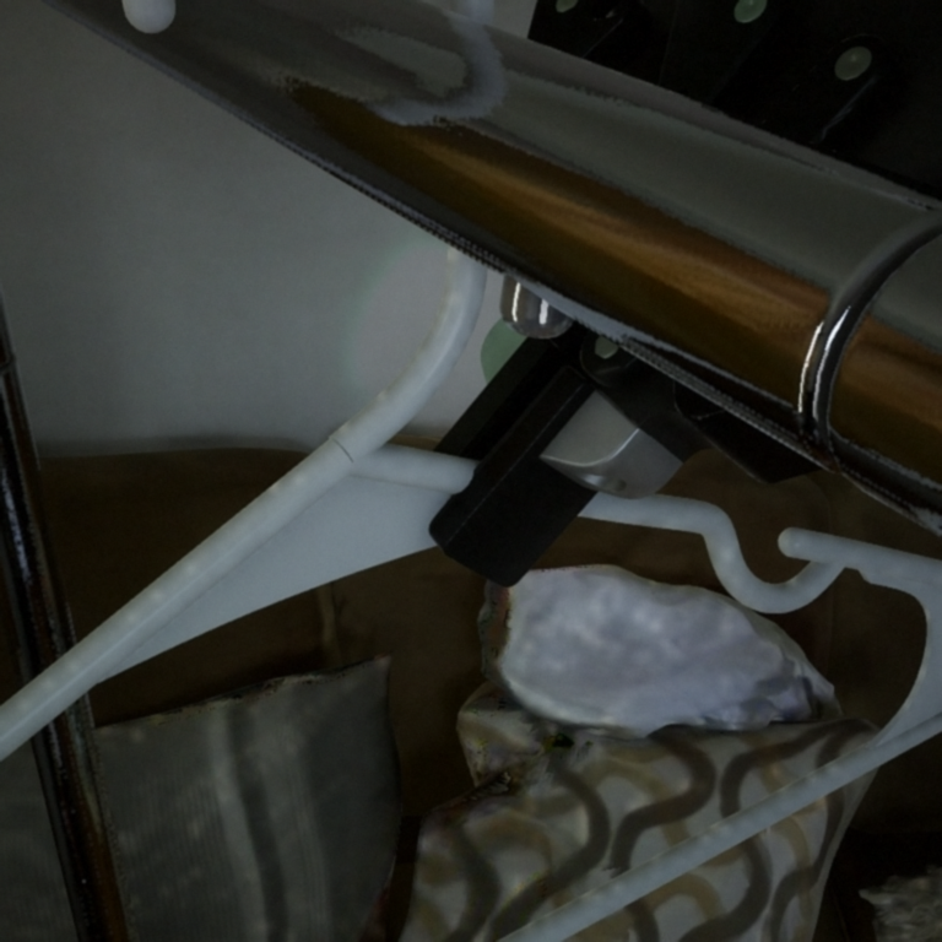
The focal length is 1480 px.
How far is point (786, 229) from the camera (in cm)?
12.7
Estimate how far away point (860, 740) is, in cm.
145.1
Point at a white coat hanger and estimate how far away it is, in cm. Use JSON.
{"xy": [341, 510], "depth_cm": 24.1}
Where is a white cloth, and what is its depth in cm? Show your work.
Location: (645, 677)
Endpoints: (482, 660), (792, 639)
Size in the image = sqrt((792 - 482)^2 + (660 - 639)^2) = 311 px
Real size ≈ 32.3 cm
Depth = focal length * real size / size in the image = 1480 * 32.3 / 311 = 153.7 cm
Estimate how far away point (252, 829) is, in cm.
149.3
